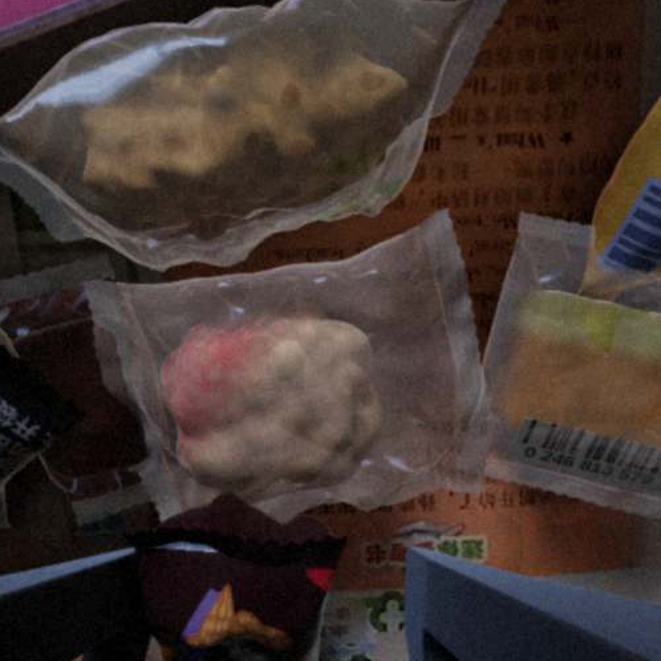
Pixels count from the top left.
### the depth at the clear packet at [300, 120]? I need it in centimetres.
~7.7 centimetres.

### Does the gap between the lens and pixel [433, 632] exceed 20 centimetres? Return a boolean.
False

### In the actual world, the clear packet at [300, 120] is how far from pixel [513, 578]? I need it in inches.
~2.4 inches.

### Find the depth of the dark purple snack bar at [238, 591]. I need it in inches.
~3.1 inches.

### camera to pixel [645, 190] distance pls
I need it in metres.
~0.100 metres.

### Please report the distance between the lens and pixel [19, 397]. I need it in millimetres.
~75 millimetres.

